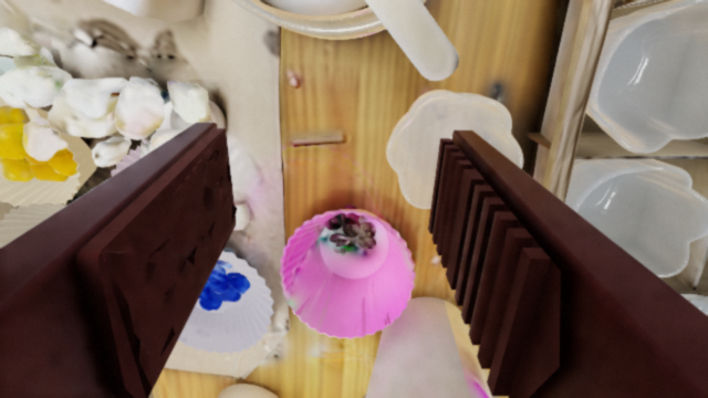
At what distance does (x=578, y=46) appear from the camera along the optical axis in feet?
0.408

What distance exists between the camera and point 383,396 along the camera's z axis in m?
0.181

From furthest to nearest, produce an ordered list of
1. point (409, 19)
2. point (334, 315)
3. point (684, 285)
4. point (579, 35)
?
point (334, 315), point (684, 285), point (579, 35), point (409, 19)

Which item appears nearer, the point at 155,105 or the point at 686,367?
the point at 686,367

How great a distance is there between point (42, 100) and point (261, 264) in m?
0.144

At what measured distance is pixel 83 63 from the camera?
0.210 metres

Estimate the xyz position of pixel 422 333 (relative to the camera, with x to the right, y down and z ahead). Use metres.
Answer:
(0.037, 0.074, 0.214)

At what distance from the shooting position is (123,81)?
7.94 inches

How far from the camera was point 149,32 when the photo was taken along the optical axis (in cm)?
20.0

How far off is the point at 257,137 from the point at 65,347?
0.621ft

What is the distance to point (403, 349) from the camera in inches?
8.09

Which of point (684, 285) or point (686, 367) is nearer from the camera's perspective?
point (686, 367)

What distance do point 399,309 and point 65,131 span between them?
7.76 inches

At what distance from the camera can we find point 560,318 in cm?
3.8

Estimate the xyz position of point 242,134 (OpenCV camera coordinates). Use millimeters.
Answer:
(-62, -36, 216)

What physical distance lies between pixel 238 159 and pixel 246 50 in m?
0.059

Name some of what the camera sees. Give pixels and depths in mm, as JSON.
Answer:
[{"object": "flat pale stick", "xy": [420, 29], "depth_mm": 102}, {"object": "pink cup", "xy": [351, 295], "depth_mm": 240}]

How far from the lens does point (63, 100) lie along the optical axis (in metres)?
0.188
